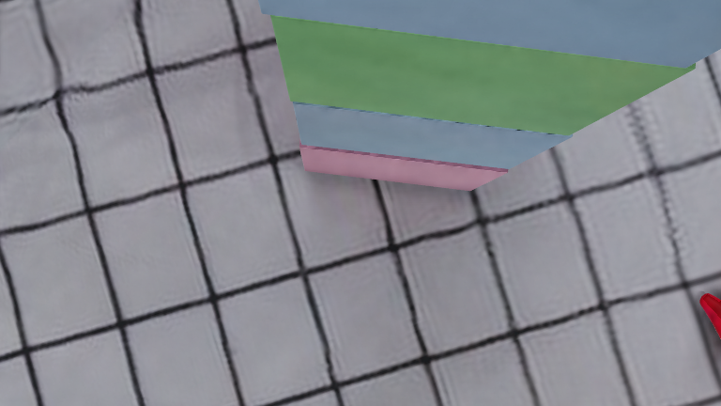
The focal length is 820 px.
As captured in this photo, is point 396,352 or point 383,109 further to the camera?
point 396,352

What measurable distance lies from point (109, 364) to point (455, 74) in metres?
0.23

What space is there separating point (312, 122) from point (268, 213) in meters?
0.12

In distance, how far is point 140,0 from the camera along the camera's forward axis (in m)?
0.35

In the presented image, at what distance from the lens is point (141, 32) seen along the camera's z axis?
344mm

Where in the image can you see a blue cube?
(318, 132)

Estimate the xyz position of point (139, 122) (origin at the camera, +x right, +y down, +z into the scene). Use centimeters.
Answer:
(-9.3, -3.4, 34.1)

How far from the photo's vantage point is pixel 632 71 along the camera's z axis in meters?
0.14

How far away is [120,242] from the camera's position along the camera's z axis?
1.104 feet

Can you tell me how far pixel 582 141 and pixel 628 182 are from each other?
0.03m

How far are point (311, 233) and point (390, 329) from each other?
0.05 metres

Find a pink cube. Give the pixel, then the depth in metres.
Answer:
[375, 163], 0.291 metres

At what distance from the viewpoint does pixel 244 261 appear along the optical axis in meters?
0.34

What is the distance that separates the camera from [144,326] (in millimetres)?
335

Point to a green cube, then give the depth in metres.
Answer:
(591, 88), 0.155 metres

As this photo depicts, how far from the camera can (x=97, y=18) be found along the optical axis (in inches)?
13.53

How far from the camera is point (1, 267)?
33.4 centimetres

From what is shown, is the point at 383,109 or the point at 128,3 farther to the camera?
the point at 128,3

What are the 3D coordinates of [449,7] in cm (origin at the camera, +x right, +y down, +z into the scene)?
(1.3, -2.8, 11.8)
